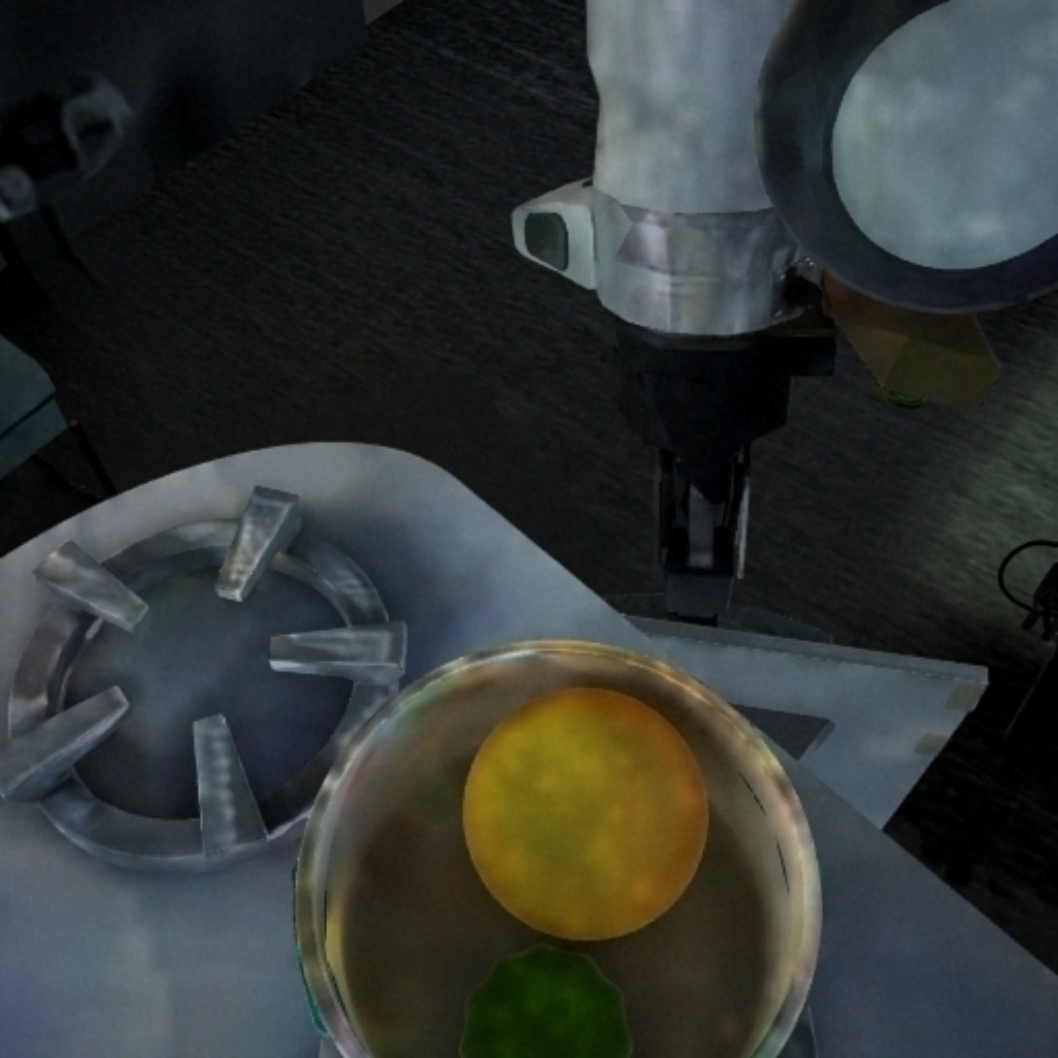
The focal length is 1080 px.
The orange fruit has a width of 63 mm.
